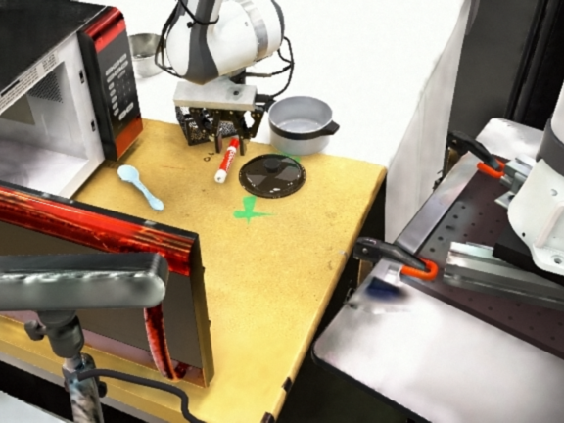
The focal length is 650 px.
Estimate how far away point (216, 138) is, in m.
1.199
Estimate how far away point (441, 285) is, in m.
0.829
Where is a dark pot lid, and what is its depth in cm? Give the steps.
Position in the image: (265, 184)
Edges: (238, 176), (306, 176)
Size in pixels = 306 - 238 = 68 px
True size: about 12.3 cm
Depth = focal length * true size / size in pixels = 650 * 12.3 / 68 = 117.6 cm
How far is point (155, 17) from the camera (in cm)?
171.7
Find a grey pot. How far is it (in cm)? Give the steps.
Position in the image: (292, 121)
Edges: (269, 130), (332, 120)
Size in pixels = sqrt((332 - 269)^2 + (130 - 120)^2) = 64 px
True size: about 12.0 cm
Depth = focal length * true size / size in pixels = 650 * 12.0 / 64 = 121.9 cm
